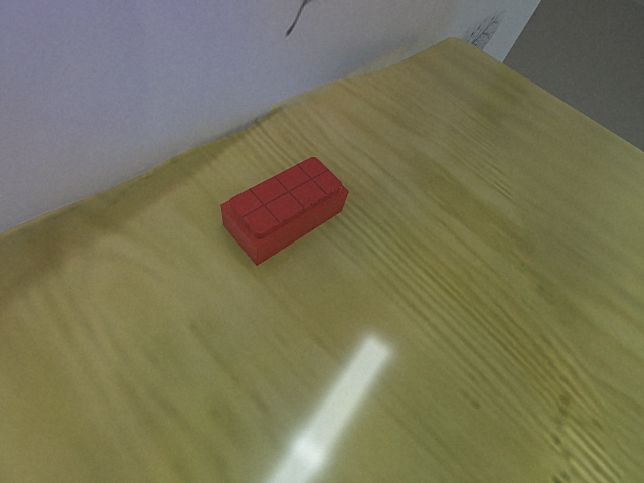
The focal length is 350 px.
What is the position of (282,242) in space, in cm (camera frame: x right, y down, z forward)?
(-2.1, 0.0, 18.8)

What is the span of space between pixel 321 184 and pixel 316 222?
22mm

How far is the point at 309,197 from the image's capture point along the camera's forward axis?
18.7cm

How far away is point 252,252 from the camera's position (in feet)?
0.59

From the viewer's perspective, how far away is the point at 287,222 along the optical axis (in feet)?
0.59

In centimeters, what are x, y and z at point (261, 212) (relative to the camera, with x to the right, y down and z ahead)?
(-3.1, -1.4, 17.7)

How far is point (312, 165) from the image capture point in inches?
7.84

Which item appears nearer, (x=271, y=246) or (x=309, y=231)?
(x=271, y=246)

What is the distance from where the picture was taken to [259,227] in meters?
0.17

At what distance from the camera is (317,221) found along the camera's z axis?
0.659ft

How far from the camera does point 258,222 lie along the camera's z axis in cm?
17.4

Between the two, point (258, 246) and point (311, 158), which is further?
point (311, 158)

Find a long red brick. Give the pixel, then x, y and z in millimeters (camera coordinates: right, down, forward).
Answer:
(284,194), at (-20, -25, 185)

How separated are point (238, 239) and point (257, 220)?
21mm

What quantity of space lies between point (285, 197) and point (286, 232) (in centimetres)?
1.9

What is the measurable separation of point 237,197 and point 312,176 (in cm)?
4.3

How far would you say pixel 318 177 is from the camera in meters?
0.20
